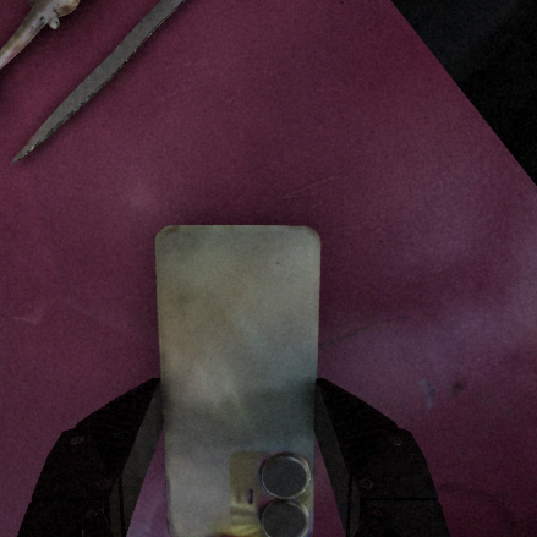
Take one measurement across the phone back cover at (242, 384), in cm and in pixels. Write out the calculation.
Real size ≈ 7.5 cm
Endpoints: (160, 384), (315, 384)
Size in the image = 315 − 160 = 155 px
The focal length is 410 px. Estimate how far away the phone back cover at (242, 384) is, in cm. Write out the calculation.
Distance from the camera = focal length × real size ÷ size in the image = 410 × 7.5 ÷ 155 = 19.8 cm
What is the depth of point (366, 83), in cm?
21.2
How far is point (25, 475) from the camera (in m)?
0.253
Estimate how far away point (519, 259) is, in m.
0.228
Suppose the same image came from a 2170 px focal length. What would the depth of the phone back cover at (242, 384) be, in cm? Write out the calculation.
Distance from the camera = focal length × real size ÷ size in the image = 2170 × 7.5 ÷ 155 = 105.0 cm
